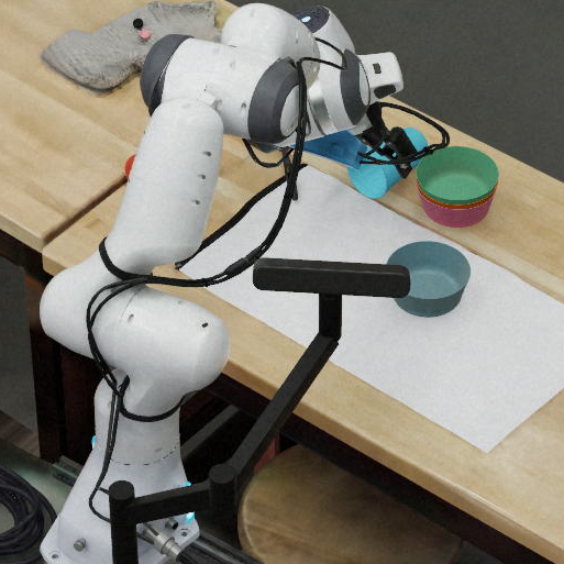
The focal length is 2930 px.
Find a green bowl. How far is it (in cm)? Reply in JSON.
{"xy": [468, 168], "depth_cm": 433.7}
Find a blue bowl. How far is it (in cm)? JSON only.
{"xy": [431, 295], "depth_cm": 417.4}
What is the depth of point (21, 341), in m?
5.548
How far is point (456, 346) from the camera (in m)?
4.103
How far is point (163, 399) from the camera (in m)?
3.706
